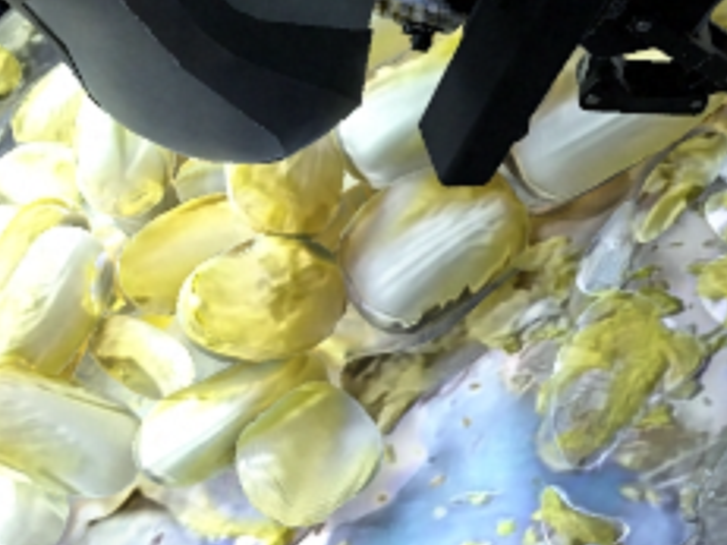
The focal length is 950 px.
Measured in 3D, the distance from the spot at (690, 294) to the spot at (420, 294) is 15.2 cm.
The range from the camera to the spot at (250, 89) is 26.4 cm.
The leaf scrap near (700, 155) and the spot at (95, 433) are 42.2 cm apart.
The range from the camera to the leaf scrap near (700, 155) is 59.5 cm.
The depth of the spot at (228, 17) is 24.1 cm.
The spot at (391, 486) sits 57.1 cm from the camera.
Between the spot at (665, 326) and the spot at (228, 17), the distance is 37.7 cm.
